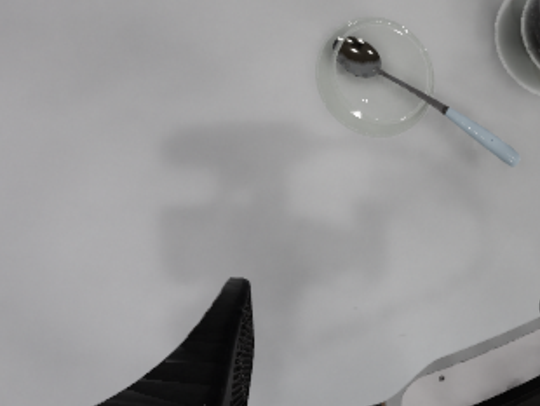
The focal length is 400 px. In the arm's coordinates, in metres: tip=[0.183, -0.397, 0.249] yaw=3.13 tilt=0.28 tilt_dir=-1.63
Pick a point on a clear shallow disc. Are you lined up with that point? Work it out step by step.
Clear shallow disc: pixel (408, 63)
Going straight down, the gripper lands at: (331, 210)
Error right in the picture ≈ 0.061 m
Error up in the picture ≈ 0.108 m
Picture right, in the arm's axes = (cos(yaw), sin(yaw)) = (cos(3.13), sin(3.13)) = (-1.000, 0.012)
Picture up, in the arm's axes = (-sin(yaw), cos(yaw)) = (-0.012, -1.000)
Move = error right × picture right + error up × picture up = 0.061 × (-1.000, 0.012) + 0.108 × (-0.012, -1.000) = (-0.062, -0.107) m
Target = tip + move = (0.183, -0.397) + (-0.062, -0.107) = (0.121, -0.504) m
Length of the move = √((-0.062)² + (-0.107)²) = 0.124 m
Lined up (within 0.02 m)? 0.124 ≥ 0.02, so no
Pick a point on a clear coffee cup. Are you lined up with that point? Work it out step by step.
Clear coffee cup: pixel (537, 74)
Going straight down, the gripper lands at: (331, 210)
Error right in the picture ≈ 0.144 m
Error up in the picture ≈ 0.100 m
Picture right, in the arm's axes = (cos(yaw), sin(yaw)) = (cos(3.13), sin(3.13)) = (-1.000, 0.012)
Picture up, in the arm's axes = (-sin(yaw), cos(yaw)) = (-0.012, -1.000)
Move = error right × picture right + error up × picture up = 0.144 × (-1.000, 0.012) + 0.100 × (-0.012, -1.000) = (-0.145, -0.098) m
Target = tip + move = (0.183, -0.397) + (-0.145, -0.098) = (0.038, -0.495) m
Length of the move = √((-0.145)² + (-0.098)²) = 0.175 m
Lined up (within 0.02 m)? 0.175 ≥ 0.02, so no
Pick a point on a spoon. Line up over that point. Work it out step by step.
Spoon: pixel (354, 47)
Going straight down, the gripper lands at: (331, 210)
Error right in the picture ≈ 0.019 m
Error up in the picture ≈ 0.117 m
Picture right, in the arm's axes = (cos(yaw), sin(yaw)) = (cos(3.13), sin(3.13)) = (-1.000, 0.012)
Picture up, in the arm's axes = (-sin(yaw), cos(yaw)) = (-0.012, -1.000)
Move = error right × picture right + error up × picture up = 0.019 × (-1.000, 0.012) + 0.117 × (-0.012, -1.000) = (-0.020, -0.117) m
Target = tip + move = (0.183, -0.397) + (-0.020, -0.117) = (0.163, -0.514) m
Length of the move = √((-0.020)² + (-0.117)²) = 0.119 m
Already lined up (within 0.02 m)? 0.119 ≥ 0.02, so no
